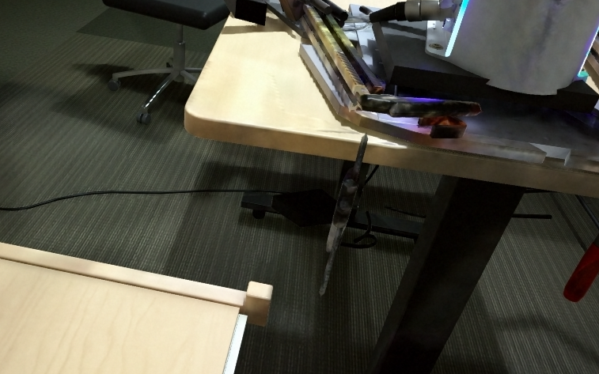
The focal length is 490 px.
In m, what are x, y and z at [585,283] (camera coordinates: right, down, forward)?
(0.338, 0.115, 0.608)

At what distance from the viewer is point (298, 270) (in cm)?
148.7

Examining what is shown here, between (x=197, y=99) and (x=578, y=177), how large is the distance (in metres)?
0.39

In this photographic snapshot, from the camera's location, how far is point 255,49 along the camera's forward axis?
0.65 meters

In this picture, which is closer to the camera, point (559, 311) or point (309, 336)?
point (309, 336)

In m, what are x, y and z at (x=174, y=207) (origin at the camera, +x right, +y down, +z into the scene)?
(-0.423, 0.070, 1.634)

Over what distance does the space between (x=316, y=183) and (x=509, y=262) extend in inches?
28.18

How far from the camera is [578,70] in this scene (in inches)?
22.21

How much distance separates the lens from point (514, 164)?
50.5cm

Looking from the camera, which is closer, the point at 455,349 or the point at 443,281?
the point at 443,281

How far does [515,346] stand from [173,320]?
1233mm

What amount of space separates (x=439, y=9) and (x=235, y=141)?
0.31 metres

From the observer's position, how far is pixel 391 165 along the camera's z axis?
0.51m

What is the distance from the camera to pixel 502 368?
132.0 centimetres

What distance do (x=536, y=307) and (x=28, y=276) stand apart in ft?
4.87

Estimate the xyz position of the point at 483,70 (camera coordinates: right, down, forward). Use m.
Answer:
(0.192, -0.122, 0.536)

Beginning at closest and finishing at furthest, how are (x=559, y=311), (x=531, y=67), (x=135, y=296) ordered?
(x=135, y=296), (x=531, y=67), (x=559, y=311)

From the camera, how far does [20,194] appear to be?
1559 mm

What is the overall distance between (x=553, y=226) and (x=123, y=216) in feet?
5.12

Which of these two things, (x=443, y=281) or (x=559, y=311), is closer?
(x=443, y=281)

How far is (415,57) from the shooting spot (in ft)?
1.83

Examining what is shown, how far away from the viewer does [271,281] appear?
1433 mm

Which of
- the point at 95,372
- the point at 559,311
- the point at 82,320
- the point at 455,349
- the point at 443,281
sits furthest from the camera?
the point at 559,311
